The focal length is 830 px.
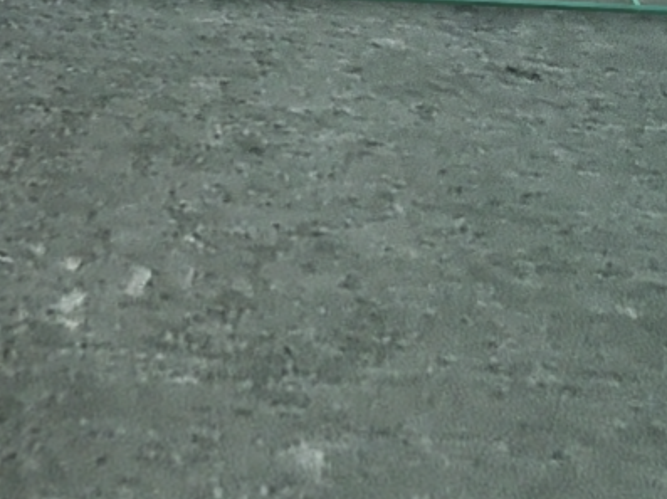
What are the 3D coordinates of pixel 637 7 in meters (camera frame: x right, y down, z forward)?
(0.161, -0.128, 0.467)

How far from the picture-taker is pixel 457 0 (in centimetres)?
44.1

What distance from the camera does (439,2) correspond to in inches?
17.29

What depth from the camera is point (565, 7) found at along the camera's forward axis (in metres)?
0.46

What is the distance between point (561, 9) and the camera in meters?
0.46

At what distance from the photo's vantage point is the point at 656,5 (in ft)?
1.55

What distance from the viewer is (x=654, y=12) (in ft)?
1.54

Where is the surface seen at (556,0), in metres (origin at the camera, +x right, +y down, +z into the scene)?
(0.116, -0.130, 0.457)

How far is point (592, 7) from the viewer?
0.46m

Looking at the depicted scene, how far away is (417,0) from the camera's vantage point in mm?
436

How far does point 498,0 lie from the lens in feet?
1.47
